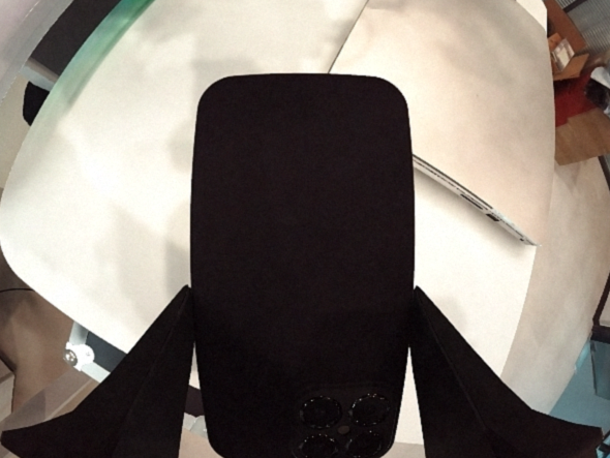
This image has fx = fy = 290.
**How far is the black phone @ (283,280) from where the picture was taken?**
Approximately 95mm.

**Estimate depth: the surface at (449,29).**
Around 183mm.

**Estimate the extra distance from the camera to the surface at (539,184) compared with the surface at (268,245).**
That's about 98mm.

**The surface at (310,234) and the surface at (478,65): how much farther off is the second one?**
by 91mm

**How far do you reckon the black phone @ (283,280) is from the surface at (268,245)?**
About 13mm, straight-line.

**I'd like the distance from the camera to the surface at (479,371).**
About 64mm from the camera.

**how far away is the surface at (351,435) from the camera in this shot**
About 92mm.

